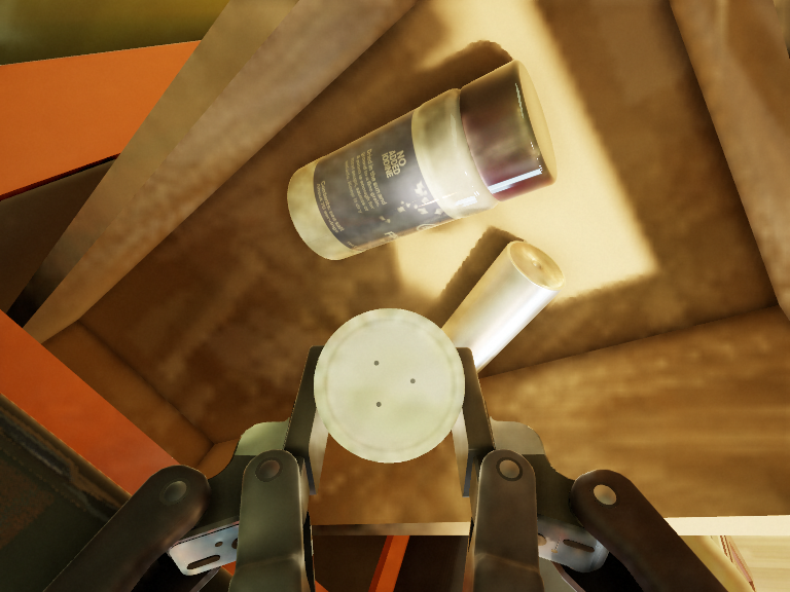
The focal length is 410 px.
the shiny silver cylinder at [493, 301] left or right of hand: Right
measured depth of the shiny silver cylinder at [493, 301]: 7.2 inches
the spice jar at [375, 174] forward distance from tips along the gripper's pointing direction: 2.1 inches
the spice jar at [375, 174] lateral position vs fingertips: 0.2 inches left
